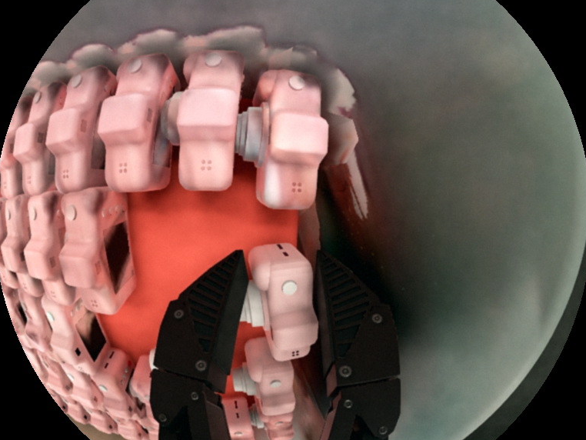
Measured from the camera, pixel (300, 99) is 9.5 centimeters away.
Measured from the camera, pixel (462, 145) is 5.8 centimeters away.
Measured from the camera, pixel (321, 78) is 10.2 centimeters away.
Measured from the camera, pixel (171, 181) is 12.9 centimeters away.
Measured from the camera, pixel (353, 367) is 5.8 centimeters away.
